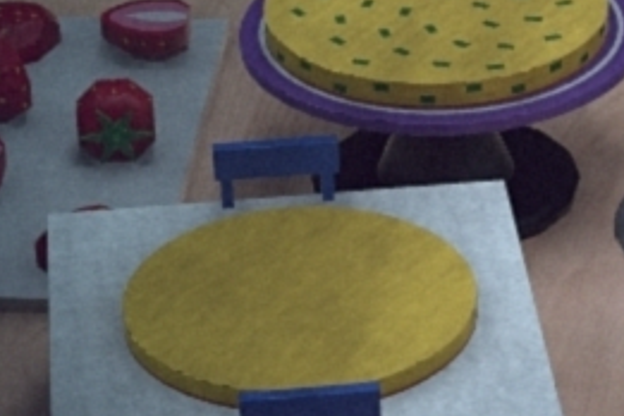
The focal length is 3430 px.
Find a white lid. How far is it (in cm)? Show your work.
Location: (113, 410)
Edge pixels: (50, 328), (530, 288)
Size in pixels = sqrt((530 - 50)**2 + (328 - 288)**2) = 482 px
Physical size ~ 19.1 cm
Distance = focal length * physical size / size in pixels = 3430 * 19.1 / 482 = 135.9 cm
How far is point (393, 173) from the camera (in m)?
1.582
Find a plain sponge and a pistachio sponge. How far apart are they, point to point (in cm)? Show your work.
Plain sponge: pixel (319, 323), depth ~ 133.9 cm
Pistachio sponge: pixel (436, 32), depth ~ 152.9 cm
Gap in the image plane ~ 12.9 cm
Depth gap = 152.9 - 133.9 = 19.0 cm
Straight-line distance = sqrt(gap in the image plane**2 + depth gap**2) = sqrt(12.9**2 + 19.0**2) = 23.0 cm
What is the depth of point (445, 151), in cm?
157.0
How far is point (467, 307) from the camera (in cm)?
135.0
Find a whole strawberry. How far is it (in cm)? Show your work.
Location: (118, 132)
Edge pixels: (115, 78), (115, 162)
Size in pixels = 162 - 78 = 84 px
Physical size ~ 3.9 cm
Distance = focal length * physical size / size in pixels = 3430 * 3.9 / 84 = 159.2 cm
